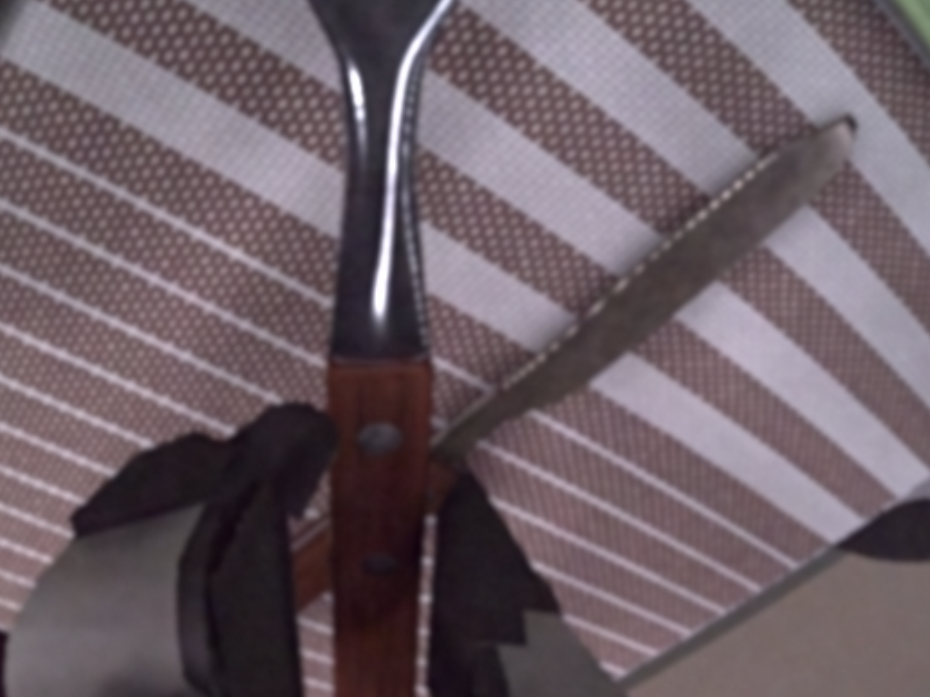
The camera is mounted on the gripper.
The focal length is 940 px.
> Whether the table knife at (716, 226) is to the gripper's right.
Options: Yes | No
Yes
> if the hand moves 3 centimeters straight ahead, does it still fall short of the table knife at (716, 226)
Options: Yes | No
Yes
